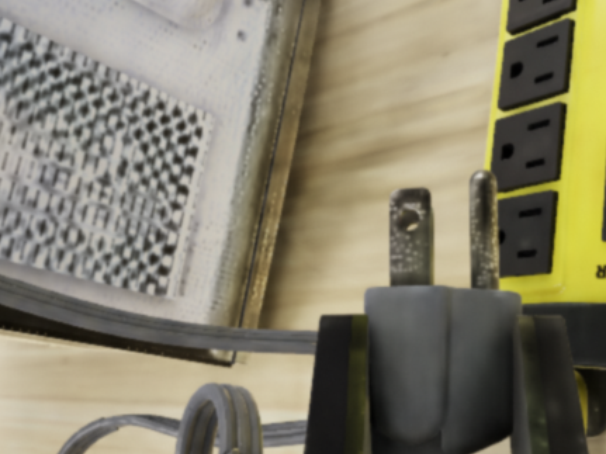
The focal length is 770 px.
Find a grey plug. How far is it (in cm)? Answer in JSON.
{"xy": [468, 335], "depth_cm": 11.5}
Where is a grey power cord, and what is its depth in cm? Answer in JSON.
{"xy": [214, 409], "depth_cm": 18.9}
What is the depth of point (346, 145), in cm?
36.8
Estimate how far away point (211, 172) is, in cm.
34.3
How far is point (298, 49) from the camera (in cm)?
38.3
